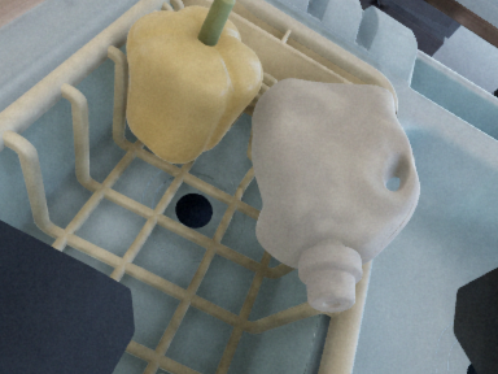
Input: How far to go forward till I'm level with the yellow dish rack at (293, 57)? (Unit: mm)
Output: 124 mm
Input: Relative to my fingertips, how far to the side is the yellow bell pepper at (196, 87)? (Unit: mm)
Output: 34 mm to the left
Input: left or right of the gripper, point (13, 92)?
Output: Left
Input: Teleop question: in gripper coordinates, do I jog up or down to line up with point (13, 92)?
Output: Up
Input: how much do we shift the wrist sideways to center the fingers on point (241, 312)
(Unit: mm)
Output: 21 mm to the left
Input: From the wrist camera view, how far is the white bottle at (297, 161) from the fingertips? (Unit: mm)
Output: 54 mm
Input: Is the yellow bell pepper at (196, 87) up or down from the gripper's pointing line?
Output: Up
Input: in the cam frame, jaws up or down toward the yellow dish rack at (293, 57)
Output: Up
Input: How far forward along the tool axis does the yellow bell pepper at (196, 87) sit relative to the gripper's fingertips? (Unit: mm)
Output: 60 mm
